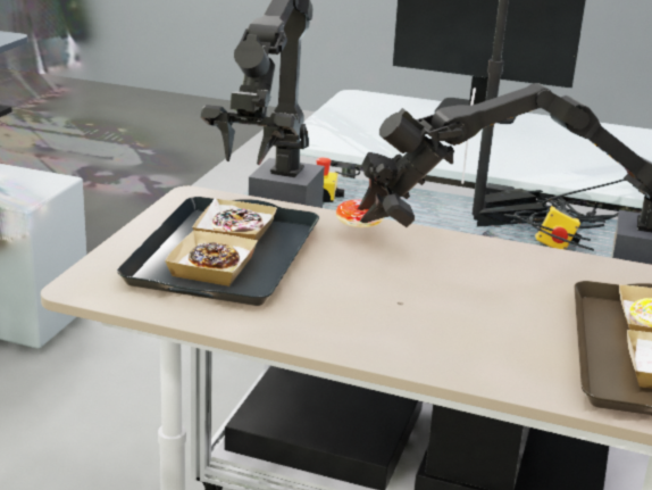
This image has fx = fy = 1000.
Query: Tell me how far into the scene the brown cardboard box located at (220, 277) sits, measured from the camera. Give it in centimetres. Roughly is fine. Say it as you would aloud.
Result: One hundred seventy-eight centimetres.
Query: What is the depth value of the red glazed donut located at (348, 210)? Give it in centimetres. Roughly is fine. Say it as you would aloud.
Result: One hundred ninety-eight centimetres.
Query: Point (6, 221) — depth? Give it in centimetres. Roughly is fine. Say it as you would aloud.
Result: Three hundred five centimetres.
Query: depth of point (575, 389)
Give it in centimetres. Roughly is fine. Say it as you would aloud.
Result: One hundred fifty-four centimetres.
